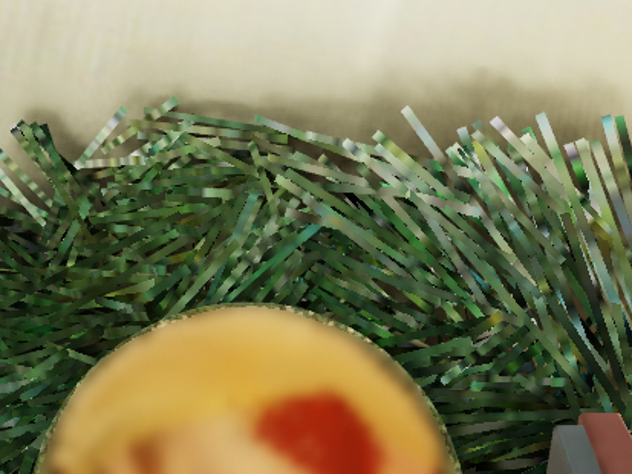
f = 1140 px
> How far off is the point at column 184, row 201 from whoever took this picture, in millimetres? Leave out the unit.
165
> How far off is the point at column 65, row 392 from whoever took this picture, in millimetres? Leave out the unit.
142
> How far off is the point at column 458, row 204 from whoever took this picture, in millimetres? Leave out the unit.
150
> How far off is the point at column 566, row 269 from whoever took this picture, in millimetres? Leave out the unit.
153
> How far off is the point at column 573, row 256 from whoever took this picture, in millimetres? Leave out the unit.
153
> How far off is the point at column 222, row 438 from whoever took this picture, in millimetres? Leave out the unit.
106
